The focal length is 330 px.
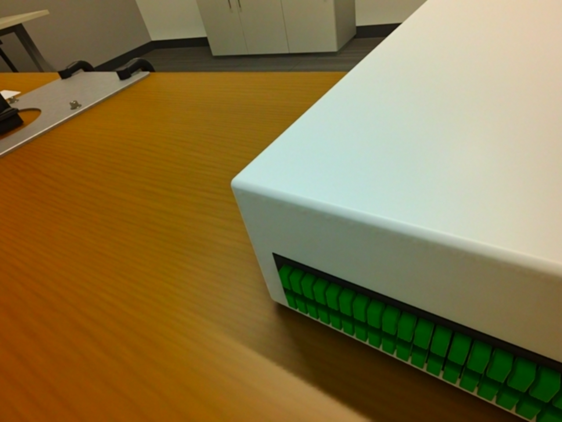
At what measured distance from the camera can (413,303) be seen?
98 mm

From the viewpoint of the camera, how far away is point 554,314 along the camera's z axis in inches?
2.87

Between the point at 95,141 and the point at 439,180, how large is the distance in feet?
1.21

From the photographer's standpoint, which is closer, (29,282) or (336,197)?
(336,197)

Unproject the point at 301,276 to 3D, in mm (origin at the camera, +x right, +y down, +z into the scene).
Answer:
(7, 24, 120)

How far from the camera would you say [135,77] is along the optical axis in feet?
1.66

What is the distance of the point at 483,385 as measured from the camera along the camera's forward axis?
97 mm

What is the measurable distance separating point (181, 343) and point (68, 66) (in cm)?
63.5

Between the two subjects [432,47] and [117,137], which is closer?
[432,47]

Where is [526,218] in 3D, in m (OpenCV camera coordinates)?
(0.057, 0.002, 0.077)

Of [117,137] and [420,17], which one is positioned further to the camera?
[117,137]

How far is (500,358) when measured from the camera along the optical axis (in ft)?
0.29

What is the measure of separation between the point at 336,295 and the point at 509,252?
54 mm

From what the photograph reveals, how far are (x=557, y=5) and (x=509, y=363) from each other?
0.661 feet

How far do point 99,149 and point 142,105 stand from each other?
0.10 metres

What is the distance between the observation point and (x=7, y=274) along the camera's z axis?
0.715 ft

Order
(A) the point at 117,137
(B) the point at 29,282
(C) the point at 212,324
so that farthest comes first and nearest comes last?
(A) the point at 117,137 > (B) the point at 29,282 > (C) the point at 212,324

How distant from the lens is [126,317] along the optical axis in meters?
0.17

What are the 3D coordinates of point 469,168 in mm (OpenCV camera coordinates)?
(54, -12, 94)

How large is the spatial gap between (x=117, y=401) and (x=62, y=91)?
1.810 feet

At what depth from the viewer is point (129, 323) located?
0.17 meters

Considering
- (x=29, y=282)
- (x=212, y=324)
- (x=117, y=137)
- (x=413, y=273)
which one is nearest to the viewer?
(x=413, y=273)

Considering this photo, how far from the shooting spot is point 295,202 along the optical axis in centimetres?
10.0
